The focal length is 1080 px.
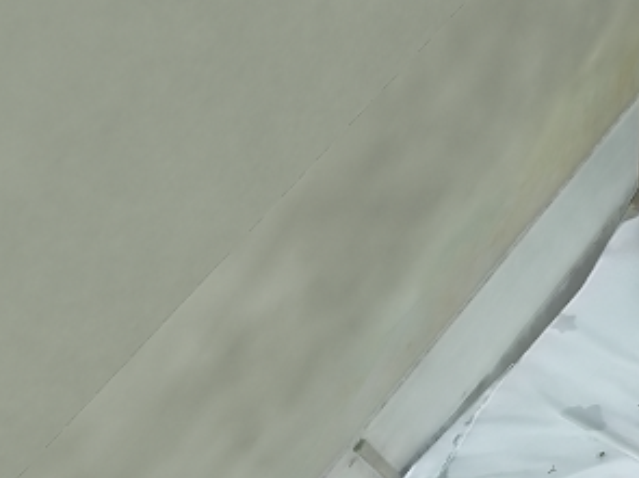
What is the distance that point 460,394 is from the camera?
1513 mm

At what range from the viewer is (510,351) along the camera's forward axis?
1584mm

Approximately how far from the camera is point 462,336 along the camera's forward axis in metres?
1.41

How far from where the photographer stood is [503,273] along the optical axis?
4.604 feet

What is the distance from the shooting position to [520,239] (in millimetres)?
1392
